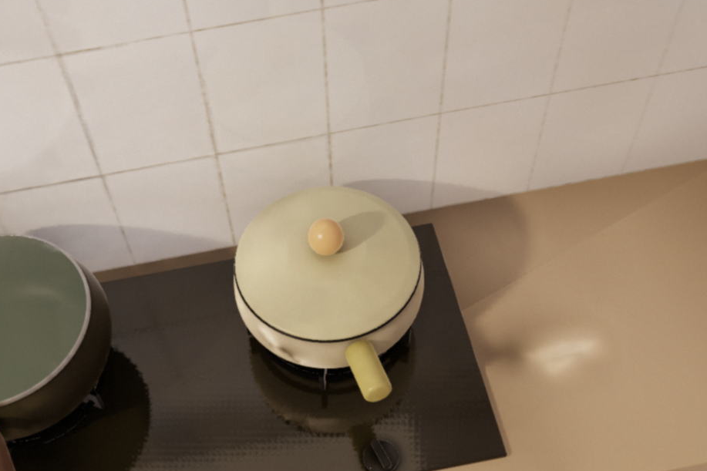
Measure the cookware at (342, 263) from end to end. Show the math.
Real span ≈ 23.4 cm
Edges: (235, 263), (419, 263)
Apparent span = 419 − 235 = 184 px
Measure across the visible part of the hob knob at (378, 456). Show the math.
Real span ≈ 4.5 cm
Edges: (363, 451), (397, 462)
Apparent span = √((397 − 363)² + (462 − 451)²) = 36 px
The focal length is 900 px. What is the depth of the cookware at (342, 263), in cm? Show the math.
Distance from the camera = focal length × real span / apparent span = 900 × 23.4 / 184 = 114.5 cm
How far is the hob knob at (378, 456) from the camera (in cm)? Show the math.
Distance from the camera = focal length × real span / apparent span = 900 × 4.5 / 36 = 112.5 cm
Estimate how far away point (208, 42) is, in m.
1.033
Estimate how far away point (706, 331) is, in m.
1.245
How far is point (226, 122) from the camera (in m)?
1.142
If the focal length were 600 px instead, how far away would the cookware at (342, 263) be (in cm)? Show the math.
Distance from the camera = focal length × real span / apparent span = 600 × 23.4 / 184 = 76.3 cm
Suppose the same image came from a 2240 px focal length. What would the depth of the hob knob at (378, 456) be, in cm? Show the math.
Distance from the camera = focal length × real span / apparent span = 2240 × 4.5 / 36 = 280.0 cm
